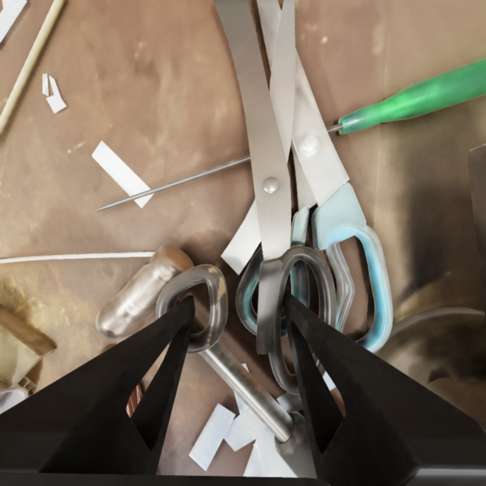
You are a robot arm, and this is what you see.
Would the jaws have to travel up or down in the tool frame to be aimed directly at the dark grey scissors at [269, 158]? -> up
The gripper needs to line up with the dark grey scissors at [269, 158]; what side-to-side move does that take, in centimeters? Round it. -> right: 2cm
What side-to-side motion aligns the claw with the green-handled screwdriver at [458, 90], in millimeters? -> right: 115mm
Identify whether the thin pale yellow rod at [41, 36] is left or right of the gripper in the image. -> left
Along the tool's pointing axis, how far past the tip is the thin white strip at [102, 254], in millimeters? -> around 39mm
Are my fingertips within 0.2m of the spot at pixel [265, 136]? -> yes
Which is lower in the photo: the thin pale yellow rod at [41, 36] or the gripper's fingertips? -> the gripper's fingertips
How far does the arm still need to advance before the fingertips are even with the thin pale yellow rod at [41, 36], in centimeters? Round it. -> around 11cm
